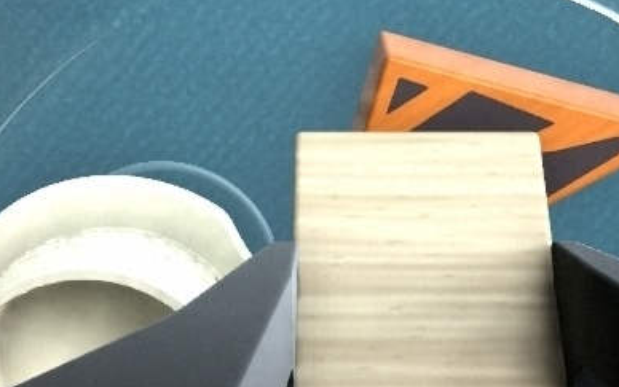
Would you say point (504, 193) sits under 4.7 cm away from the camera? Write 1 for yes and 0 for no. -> 0
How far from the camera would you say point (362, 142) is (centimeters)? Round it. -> around 11 cm
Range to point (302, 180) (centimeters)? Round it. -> around 11 cm
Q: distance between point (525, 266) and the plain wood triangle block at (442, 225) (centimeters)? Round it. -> around 1 cm
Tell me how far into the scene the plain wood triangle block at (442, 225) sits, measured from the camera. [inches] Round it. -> around 4 in
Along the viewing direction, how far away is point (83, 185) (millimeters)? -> around 165 mm
